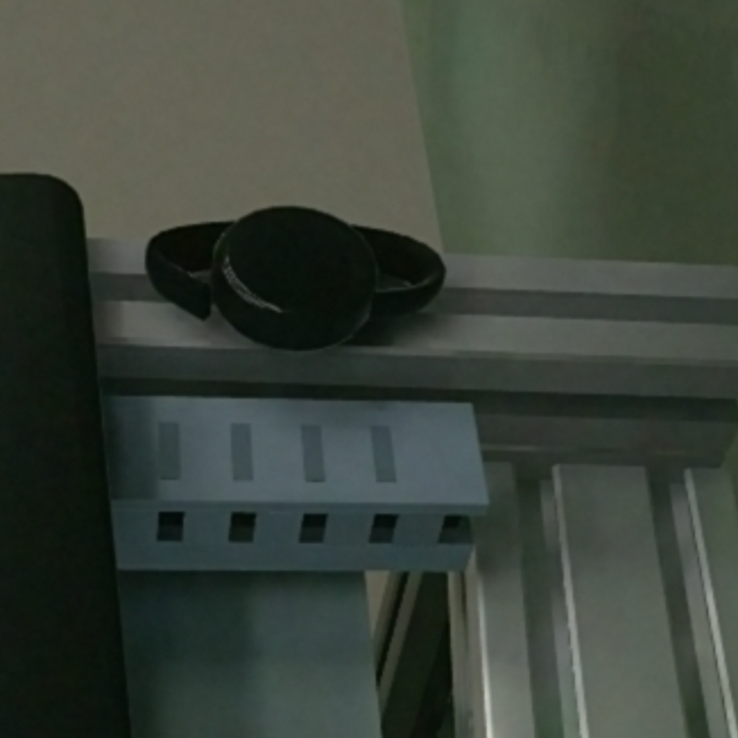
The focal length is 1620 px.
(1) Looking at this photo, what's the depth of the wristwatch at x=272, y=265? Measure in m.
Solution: ~0.323 metres
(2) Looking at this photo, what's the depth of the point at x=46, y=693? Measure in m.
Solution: ~0.254 metres
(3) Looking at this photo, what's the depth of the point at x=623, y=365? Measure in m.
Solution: ~0.339 metres
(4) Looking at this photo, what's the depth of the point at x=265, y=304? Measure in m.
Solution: ~0.317 metres
